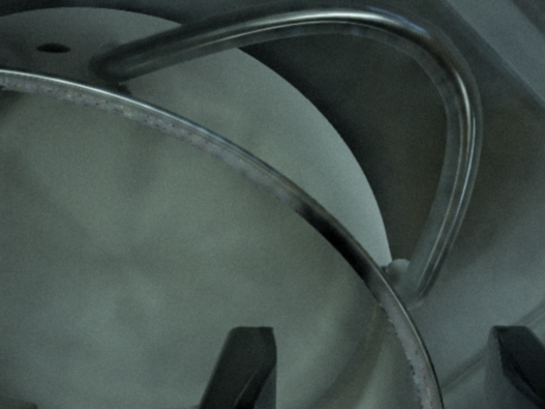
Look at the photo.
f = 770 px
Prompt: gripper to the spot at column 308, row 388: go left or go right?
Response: left

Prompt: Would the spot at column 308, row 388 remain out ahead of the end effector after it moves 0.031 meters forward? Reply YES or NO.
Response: YES

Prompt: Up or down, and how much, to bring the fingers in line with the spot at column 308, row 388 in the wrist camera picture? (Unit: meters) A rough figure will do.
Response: 0.03 down

